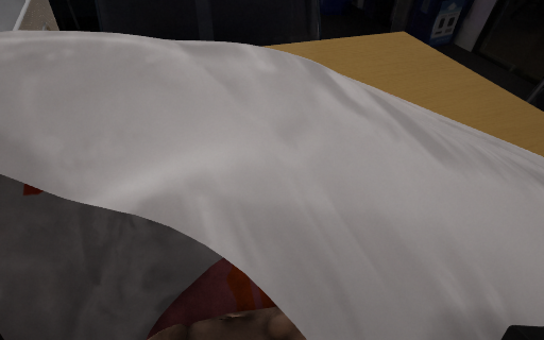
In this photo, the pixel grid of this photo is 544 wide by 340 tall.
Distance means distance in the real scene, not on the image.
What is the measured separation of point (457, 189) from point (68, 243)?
232 mm

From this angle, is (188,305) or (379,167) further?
(188,305)

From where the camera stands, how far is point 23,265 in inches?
6.56

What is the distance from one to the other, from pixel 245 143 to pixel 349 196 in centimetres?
3.1

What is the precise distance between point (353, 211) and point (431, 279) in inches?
0.88

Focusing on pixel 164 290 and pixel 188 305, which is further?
pixel 164 290

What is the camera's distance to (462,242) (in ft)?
0.260

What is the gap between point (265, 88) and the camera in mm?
98

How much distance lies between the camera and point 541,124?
0.494 metres

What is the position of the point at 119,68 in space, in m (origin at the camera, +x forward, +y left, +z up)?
(0.084, 0.042, 0.028)

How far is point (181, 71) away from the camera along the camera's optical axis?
9.2 cm

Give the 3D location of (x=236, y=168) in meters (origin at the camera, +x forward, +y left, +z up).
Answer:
(0.077, 0.009, 0.000)

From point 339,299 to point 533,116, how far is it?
2.085 ft

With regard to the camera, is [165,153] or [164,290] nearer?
[165,153]

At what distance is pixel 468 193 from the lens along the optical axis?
3.57 inches

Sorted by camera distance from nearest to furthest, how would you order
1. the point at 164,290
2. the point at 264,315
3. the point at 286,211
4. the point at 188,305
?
the point at 286,211
the point at 264,315
the point at 188,305
the point at 164,290

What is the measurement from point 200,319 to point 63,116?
0.559 feet

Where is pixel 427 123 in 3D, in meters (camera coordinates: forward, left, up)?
(0.119, -0.061, 0.018)

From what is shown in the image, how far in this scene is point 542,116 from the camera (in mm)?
513

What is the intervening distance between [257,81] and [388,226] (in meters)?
0.059

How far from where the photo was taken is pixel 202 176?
0.073 meters

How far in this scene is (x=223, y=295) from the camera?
8.28 inches

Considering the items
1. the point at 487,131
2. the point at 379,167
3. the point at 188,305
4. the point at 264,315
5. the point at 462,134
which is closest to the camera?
the point at 379,167
